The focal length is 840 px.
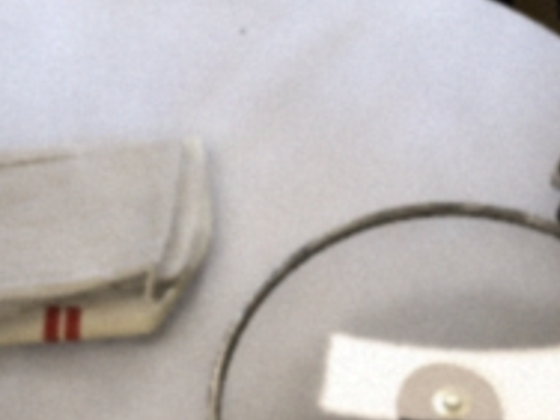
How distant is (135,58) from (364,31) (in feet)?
0.648

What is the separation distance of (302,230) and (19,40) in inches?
14.07

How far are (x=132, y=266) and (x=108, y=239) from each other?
3.7cm

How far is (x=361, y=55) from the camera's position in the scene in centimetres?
70.0

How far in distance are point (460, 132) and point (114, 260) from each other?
0.265m

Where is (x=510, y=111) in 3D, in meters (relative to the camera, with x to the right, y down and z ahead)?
(0.177, -0.076, 0.628)

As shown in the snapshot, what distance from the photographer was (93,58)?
743mm

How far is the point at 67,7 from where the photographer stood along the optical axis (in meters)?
0.804

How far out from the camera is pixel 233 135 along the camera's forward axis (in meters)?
0.651

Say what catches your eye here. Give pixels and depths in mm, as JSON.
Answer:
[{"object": "white folded towel", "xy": [61, 248], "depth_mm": 561}]

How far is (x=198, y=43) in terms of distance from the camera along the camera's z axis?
0.740m

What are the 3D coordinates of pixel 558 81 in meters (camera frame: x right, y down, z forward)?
(0.221, -0.102, 0.645)

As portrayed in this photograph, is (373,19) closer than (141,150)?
No

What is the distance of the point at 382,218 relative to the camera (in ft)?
1.648

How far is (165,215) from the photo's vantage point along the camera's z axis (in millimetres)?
557

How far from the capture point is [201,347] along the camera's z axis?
52.1 cm
